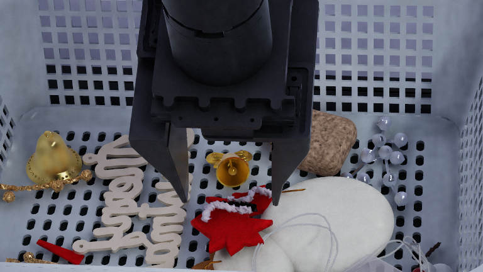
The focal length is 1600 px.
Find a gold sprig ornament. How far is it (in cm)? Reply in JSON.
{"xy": [85, 177], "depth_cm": 102.8}
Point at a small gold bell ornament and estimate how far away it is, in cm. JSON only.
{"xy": [233, 171], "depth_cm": 101.4}
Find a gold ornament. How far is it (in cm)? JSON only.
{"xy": [53, 163], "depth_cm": 102.7}
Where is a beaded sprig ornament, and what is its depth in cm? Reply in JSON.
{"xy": [385, 153], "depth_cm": 101.7}
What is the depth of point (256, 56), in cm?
87.8
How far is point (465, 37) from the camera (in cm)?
100.5
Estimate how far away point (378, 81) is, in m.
1.037
